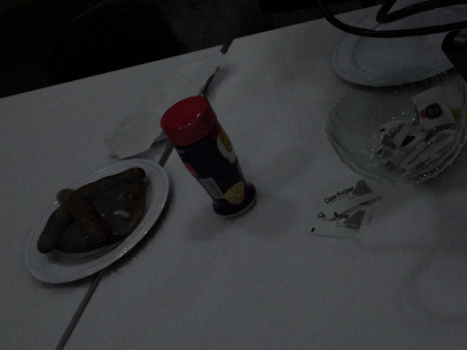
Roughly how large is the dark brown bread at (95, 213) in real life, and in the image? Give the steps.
Physical size ≈ 11.8 cm
Edges: (43, 230), (145, 198)
Apparent size = √((145 − 43)² + (230 − 198)²) = 107 px
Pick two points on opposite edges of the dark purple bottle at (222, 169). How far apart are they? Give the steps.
Physical size ≈ 4.4 cm
Edges: (199, 184), (238, 160)
Apparent size = √((238 − 199)² + (184 − 160)²) = 46 px
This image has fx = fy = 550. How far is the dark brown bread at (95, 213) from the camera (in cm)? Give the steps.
Distance = focal length × physical size / apparent size = 550 × 11.8 / 107 = 60.7 cm
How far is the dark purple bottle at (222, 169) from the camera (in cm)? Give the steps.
Distance = focal length × physical size / apparent size = 550 × 4.4 / 46 = 52.6 cm
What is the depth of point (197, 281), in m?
0.513
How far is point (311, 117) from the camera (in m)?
0.628
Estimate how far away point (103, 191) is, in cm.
62.6
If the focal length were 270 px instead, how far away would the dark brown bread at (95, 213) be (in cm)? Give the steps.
Distance = focal length × physical size / apparent size = 270 × 11.8 / 107 = 29.8 cm
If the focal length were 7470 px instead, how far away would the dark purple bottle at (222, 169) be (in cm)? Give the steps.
Distance = focal length × physical size / apparent size = 7470 × 4.4 / 46 = 714.5 cm
